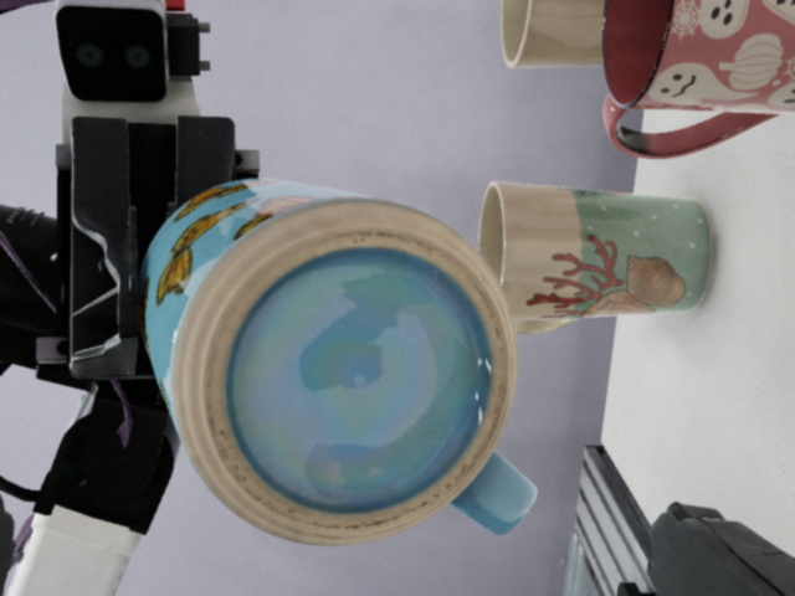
object width the blue mug located at <291, 297>	0.087 meters.
estimated depth of the blue mug located at <291, 297>	0.198 meters.
